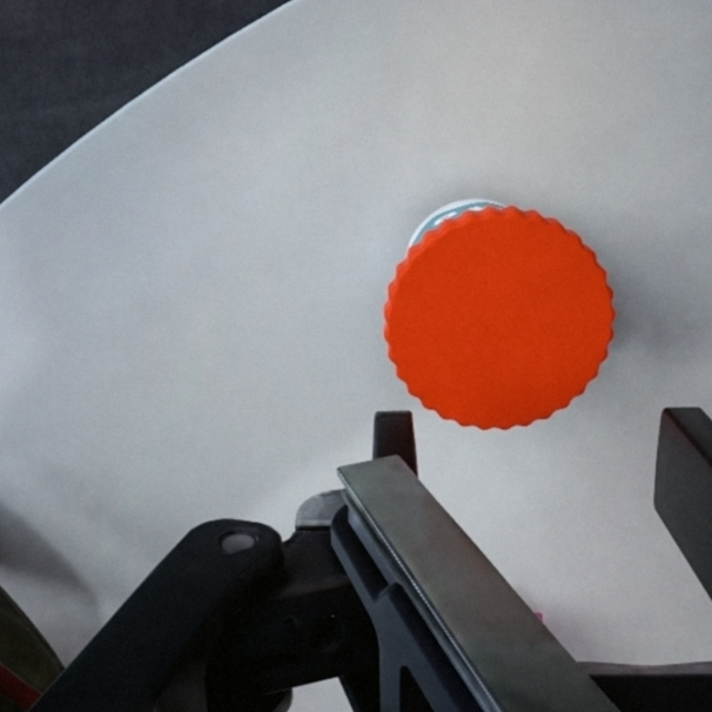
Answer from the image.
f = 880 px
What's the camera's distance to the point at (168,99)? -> Maybe 23.1 cm.
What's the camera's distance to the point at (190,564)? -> Maybe 11.4 cm.
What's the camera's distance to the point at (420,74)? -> Maybe 22.9 cm.
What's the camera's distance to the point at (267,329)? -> Maybe 25.4 cm.
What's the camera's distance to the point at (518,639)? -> Maybe 8.5 cm.
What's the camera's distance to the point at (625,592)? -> Maybe 28.4 cm.
